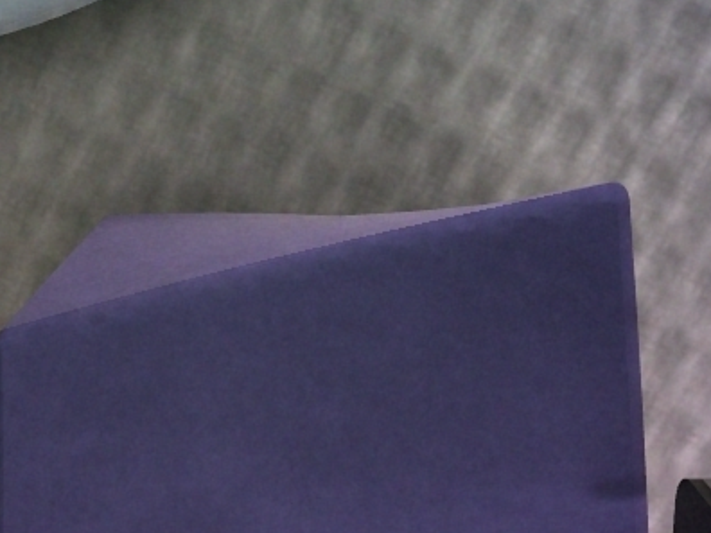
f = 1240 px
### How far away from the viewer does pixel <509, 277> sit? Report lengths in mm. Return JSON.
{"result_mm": 120}

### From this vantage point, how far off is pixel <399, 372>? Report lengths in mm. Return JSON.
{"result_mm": 121}

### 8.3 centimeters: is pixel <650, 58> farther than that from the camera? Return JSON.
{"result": true}

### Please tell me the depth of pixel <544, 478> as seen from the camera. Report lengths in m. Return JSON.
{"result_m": 0.124}

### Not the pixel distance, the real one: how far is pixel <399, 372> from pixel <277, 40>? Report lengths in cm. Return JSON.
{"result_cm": 7.7}

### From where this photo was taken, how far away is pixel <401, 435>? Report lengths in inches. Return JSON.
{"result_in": 4.8}

